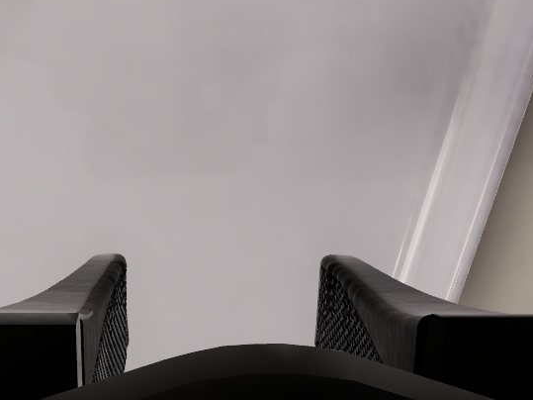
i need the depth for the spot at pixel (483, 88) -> approx. 22.1 centimetres
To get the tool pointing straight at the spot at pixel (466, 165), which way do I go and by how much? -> 6.7 centimetres right, 1.7 centimetres up
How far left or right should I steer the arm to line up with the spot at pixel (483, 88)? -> 6.9 centimetres right
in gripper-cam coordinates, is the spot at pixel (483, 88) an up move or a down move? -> up
